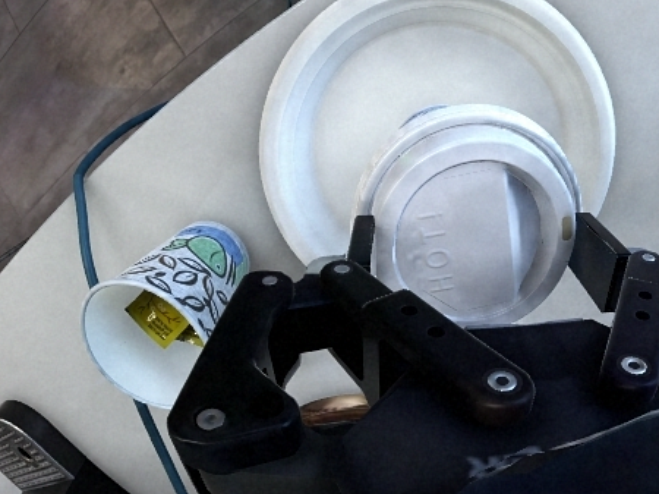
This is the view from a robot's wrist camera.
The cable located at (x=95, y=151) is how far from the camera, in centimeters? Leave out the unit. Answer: 34.0
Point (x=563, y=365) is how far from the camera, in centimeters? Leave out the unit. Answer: 8.1
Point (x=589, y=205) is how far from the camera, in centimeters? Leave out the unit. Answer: 25.8
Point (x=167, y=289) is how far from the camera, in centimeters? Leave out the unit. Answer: 22.3
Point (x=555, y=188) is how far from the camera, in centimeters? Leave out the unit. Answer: 13.8
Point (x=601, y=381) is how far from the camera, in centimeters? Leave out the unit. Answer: 7.1
